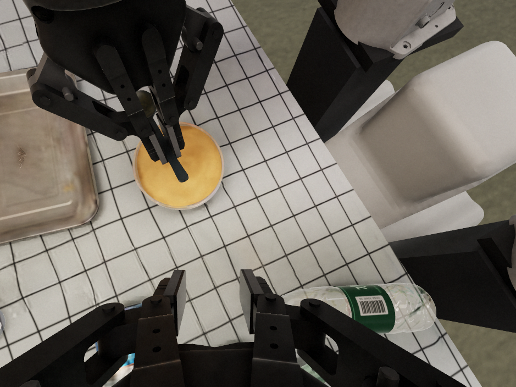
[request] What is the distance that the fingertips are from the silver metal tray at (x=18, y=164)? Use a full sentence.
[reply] The gap between the jaw tips and the silver metal tray is about 378 millimeters.
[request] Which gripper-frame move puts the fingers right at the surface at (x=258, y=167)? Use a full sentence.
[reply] The arm brings its fingertips to the surface at (x=258, y=167) by translating the gripper 74 millimeters to the right, 83 millimeters up and 245 millimeters forward.
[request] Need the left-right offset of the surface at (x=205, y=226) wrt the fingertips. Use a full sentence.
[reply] With respect to the gripper tips, the lateral displacement of the surface at (x=205, y=226) is 9 millimeters to the left.
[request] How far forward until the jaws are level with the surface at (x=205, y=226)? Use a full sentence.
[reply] The fingertips would draw even with the surface at (x=205, y=226) after a forward move of 209 millimeters.
